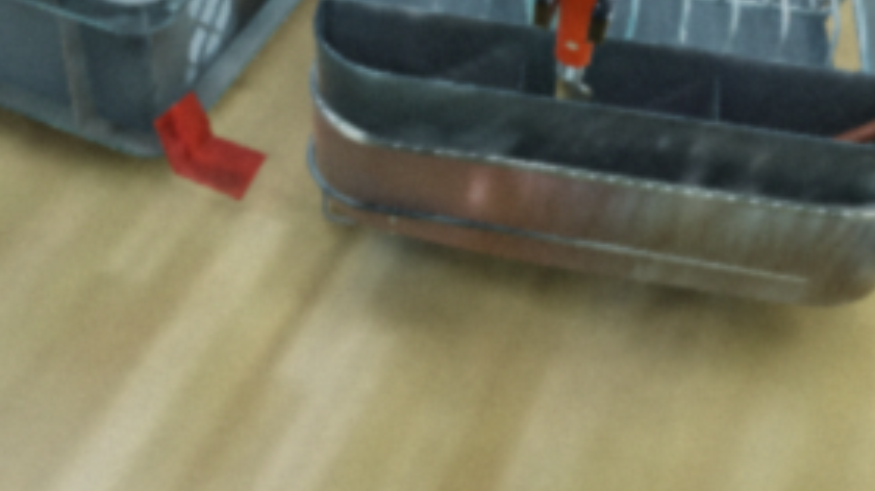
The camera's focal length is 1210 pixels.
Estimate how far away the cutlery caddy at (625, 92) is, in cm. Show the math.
Actual size ≈ 6.8 cm
Endpoints: (614, 174), (634, 38)
Apparent size = √((634 - 614)² + (174 - 38)²) = 137 px
Distance from the camera = focal length × actual size / apparent size = 1210 × 6.8 / 137 = 60.1 cm
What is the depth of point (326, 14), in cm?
60.5
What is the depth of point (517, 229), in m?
0.611
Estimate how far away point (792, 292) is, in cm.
61.5
